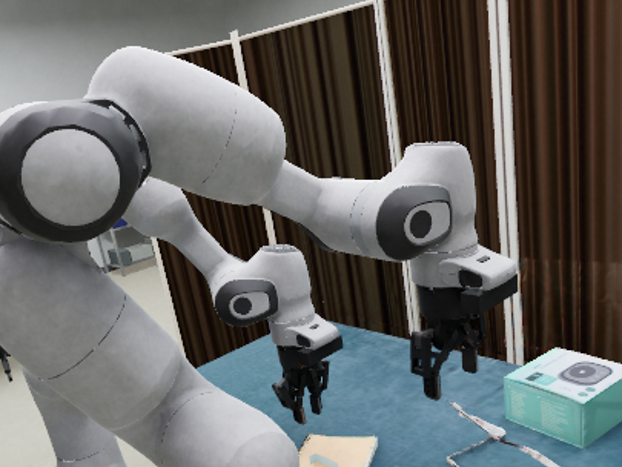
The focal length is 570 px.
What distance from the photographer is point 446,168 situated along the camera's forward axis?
2.309 ft

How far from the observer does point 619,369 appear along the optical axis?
1122mm

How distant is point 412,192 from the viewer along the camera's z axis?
0.666 m

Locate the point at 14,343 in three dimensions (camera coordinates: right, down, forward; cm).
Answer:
(-24.4, 9.0, 45.4)

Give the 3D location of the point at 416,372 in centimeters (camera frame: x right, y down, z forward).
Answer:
(14.1, 18.5, 75.5)

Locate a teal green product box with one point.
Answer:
(590, 401)

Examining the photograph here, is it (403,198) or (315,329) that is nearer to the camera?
(403,198)

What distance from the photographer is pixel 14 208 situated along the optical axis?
15.28 inches

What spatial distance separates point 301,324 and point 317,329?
0.029 meters

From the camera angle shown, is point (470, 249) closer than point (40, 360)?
No

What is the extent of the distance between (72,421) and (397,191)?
2.264 feet

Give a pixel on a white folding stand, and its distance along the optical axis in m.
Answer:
(498, 430), 1.101 m

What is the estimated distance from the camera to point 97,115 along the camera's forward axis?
0.417 m

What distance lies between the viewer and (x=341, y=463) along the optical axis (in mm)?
1090

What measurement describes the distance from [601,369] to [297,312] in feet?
2.018

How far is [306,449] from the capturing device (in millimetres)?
1153

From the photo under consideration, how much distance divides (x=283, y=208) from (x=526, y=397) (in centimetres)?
71.2

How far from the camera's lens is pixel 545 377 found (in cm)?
113.4

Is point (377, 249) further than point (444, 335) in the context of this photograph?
No
